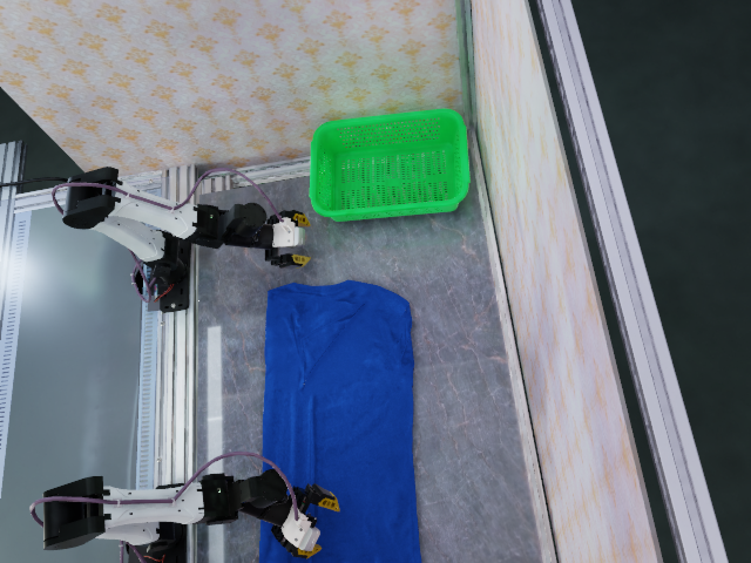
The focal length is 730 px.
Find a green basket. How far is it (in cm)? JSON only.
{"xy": [335, 203], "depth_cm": 180.9}
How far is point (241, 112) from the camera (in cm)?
176.0
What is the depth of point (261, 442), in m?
1.60
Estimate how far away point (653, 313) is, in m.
0.64
